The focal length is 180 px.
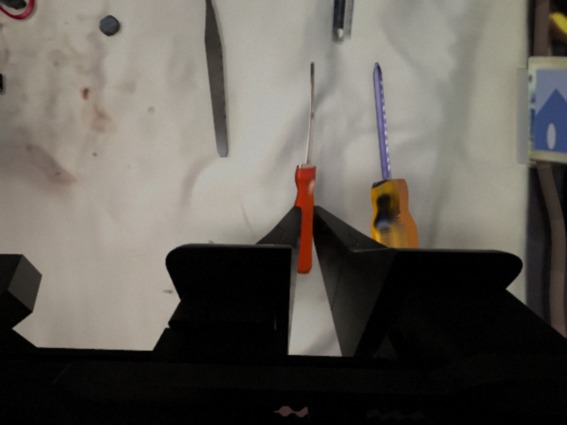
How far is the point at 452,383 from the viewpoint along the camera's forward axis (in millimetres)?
28

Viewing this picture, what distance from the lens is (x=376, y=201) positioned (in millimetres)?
117

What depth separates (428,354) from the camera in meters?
0.03

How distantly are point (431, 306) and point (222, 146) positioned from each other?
5.05 inches

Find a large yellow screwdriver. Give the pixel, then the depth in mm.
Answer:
[402, 228], 105 mm

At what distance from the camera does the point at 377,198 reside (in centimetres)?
11.5

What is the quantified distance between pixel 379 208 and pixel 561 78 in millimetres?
144

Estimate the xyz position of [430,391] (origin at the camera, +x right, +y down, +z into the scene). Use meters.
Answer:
(0.023, 0.028, 0.028)

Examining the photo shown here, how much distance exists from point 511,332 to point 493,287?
1.1 cm

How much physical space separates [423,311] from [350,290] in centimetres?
2.6

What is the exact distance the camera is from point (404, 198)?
109 mm

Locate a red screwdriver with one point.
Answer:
[304,197]

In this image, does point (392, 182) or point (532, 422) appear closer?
point (532, 422)

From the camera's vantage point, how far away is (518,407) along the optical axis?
0.03m

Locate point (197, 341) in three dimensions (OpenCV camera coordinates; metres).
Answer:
(-0.019, 0.029, 0.041)

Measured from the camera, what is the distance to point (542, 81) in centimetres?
11.6

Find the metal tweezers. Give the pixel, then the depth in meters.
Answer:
[219,110], 0.121 meters

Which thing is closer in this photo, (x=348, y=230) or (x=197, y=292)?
(x=197, y=292)

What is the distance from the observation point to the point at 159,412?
34 millimetres

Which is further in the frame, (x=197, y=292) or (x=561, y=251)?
(x=561, y=251)
